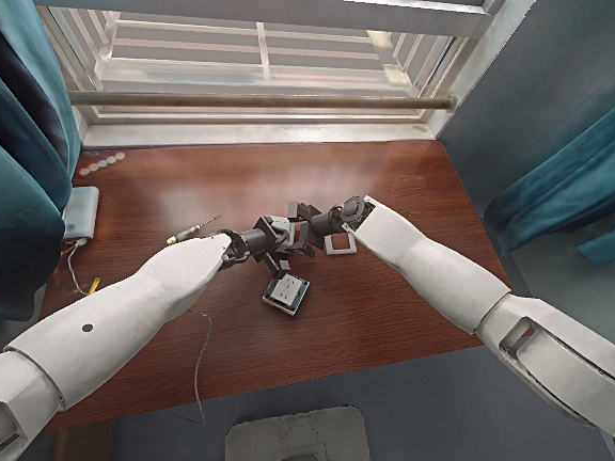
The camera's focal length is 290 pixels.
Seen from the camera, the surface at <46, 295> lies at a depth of 659 mm.
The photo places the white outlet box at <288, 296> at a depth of 689 mm.
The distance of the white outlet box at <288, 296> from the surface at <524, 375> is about 458 mm.
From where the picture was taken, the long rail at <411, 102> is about 907 mm away.
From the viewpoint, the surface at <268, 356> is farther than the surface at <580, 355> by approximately 306 mm.
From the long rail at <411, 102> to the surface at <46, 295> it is 1112 mm.
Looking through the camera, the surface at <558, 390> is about 353 mm away.
